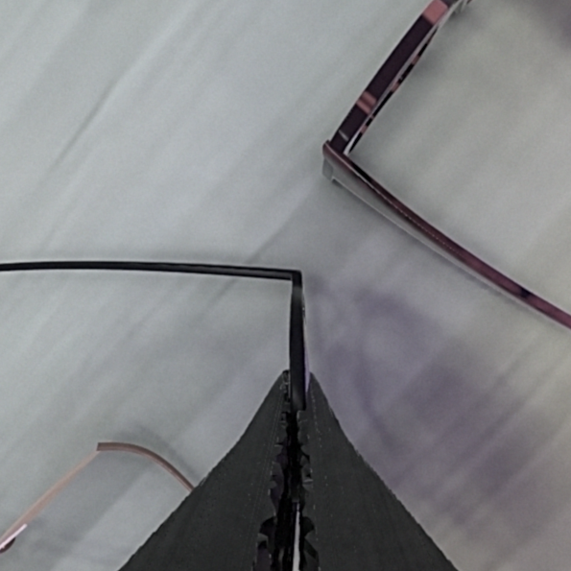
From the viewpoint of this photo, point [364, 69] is 11.3 centimeters away.
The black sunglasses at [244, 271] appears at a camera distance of 10.1 centimeters.
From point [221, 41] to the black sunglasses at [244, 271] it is 10.0 centimeters.
